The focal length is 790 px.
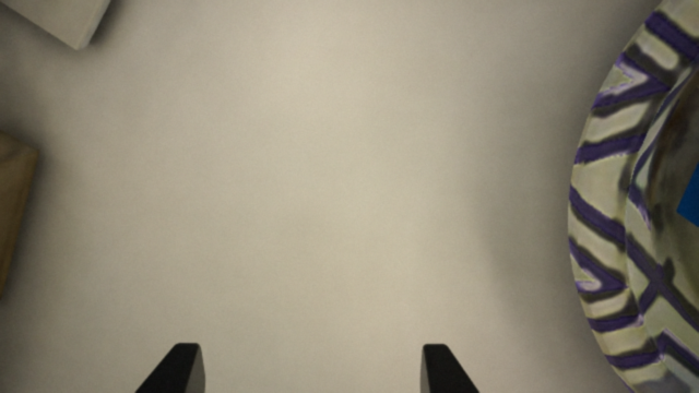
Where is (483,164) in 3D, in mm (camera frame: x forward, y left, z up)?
(232, -39, 9)

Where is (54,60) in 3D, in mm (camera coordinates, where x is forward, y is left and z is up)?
(264, 99, 46)

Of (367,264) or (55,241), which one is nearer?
(367,264)

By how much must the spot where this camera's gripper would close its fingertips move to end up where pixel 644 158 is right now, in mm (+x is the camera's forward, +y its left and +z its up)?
(53, -78, 39)

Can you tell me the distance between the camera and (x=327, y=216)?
251mm

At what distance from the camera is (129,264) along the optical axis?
27.8cm

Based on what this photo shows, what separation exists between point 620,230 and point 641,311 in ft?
0.08

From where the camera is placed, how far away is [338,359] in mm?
264

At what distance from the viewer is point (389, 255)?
9.78 inches

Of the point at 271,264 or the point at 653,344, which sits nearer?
the point at 653,344

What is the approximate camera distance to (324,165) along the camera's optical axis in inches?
9.70

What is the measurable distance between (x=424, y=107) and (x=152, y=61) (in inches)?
3.54

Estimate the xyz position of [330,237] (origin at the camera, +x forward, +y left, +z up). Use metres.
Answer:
(0.253, 0.006, -0.013)

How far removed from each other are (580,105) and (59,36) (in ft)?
0.53

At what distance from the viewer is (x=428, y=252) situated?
24.4 centimetres

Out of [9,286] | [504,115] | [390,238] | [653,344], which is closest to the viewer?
[653,344]

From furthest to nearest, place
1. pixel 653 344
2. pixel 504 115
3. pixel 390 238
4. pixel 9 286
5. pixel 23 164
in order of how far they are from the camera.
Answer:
pixel 9 286
pixel 23 164
pixel 390 238
pixel 504 115
pixel 653 344

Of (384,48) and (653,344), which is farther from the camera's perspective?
(384,48)

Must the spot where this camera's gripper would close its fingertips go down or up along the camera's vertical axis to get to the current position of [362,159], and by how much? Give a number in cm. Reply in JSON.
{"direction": "up", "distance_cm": 4.1}

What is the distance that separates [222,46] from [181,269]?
7.9 cm

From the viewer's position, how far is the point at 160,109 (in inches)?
10.15

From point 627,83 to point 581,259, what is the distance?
0.144 feet

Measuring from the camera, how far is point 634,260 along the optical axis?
0.20 meters

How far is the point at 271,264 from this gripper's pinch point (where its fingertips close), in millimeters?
124

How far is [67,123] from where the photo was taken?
270 mm

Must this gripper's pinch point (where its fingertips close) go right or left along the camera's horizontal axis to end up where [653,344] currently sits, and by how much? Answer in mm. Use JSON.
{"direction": "right", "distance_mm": 80}
